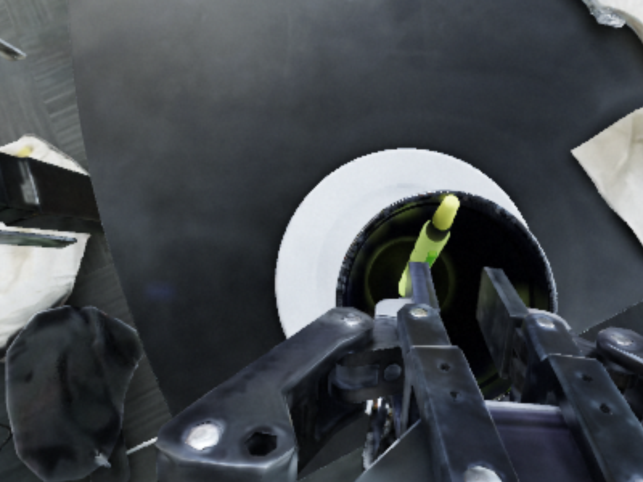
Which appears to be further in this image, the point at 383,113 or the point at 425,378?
the point at 383,113

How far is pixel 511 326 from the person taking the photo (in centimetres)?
12.9

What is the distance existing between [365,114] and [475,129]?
0.087m

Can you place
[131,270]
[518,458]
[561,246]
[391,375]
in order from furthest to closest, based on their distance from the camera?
[131,270] > [561,246] > [391,375] > [518,458]

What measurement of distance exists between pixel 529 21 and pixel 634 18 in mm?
82

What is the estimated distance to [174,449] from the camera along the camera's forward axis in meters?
0.081

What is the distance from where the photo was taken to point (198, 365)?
1.125 ft

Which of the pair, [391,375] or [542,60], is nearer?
[391,375]

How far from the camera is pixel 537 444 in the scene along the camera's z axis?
0.274 ft

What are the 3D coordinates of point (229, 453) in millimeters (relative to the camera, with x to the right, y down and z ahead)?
(-14, 34, 80)

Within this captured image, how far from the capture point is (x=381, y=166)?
323mm

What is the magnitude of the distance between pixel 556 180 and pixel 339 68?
7.58 inches

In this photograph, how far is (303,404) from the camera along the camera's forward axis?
10.2 centimetres

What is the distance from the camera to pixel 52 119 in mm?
1113

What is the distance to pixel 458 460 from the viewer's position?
7.2 centimetres

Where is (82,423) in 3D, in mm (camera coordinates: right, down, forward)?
(-443, 340, 974)

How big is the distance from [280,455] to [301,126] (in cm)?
29.1
